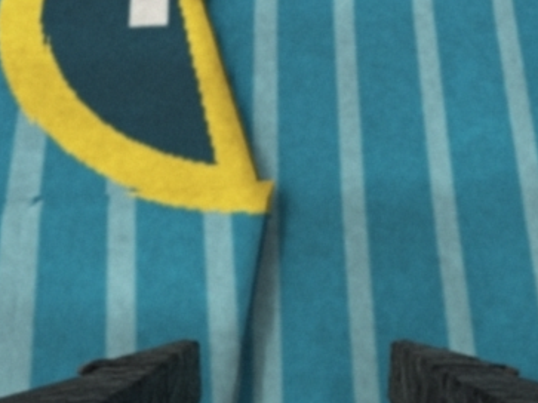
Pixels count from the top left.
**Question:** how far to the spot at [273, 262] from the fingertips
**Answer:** approximately 0.050 m

